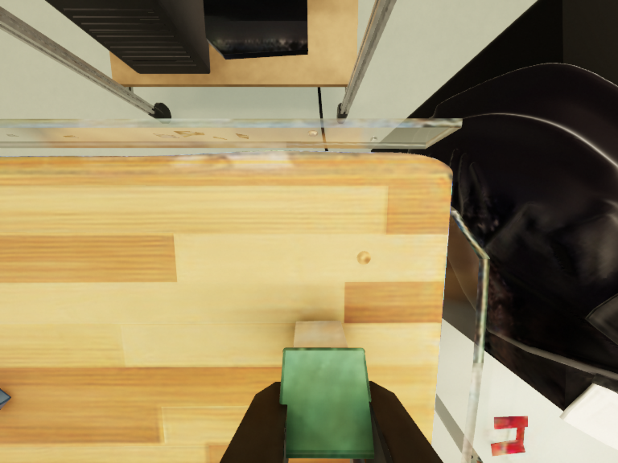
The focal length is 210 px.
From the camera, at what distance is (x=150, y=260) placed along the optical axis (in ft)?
0.43

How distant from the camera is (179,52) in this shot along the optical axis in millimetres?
386

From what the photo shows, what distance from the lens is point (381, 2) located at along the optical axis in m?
0.25

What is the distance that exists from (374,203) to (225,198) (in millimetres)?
91

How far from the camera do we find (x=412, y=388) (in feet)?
0.47

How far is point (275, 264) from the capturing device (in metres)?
0.13

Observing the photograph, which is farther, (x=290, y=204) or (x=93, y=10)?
(x=93, y=10)

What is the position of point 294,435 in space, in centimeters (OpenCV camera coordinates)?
(-0.4, 6.1, 6.2)

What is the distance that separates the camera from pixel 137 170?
0.408ft

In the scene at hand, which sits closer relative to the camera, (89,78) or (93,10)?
(93,10)

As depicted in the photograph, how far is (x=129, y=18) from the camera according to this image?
31.7 centimetres

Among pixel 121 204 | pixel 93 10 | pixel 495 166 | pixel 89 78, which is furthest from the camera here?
pixel 89 78

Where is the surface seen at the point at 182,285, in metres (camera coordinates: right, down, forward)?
(-0.082, 0.035, 0.133)

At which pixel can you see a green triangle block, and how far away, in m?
(335, 397), 0.067 m

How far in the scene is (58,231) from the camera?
129 mm

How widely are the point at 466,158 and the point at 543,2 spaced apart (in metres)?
0.13

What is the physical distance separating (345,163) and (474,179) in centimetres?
19.5

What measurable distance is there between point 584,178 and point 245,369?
0.908ft
